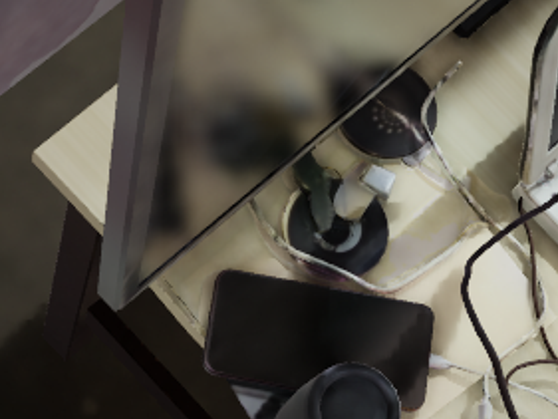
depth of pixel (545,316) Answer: ~1.28 metres
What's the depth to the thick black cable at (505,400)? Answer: ~1.15 metres
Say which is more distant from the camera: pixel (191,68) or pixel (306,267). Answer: Pixel (306,267)
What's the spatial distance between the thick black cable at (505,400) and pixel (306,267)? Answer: ~0.19 metres
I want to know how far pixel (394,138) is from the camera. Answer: ~1.30 metres
